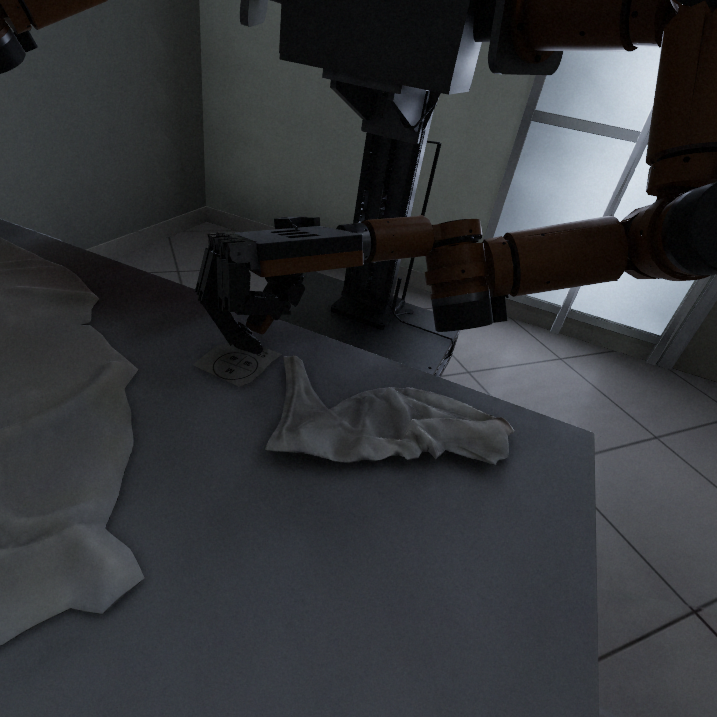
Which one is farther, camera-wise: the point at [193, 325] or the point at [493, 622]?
the point at [193, 325]

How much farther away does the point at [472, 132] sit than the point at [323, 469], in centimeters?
about 161.5 cm

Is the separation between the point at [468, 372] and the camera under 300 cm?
yes

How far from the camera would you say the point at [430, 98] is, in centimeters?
about 102.3 cm

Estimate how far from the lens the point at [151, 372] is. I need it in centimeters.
about 55.1 cm

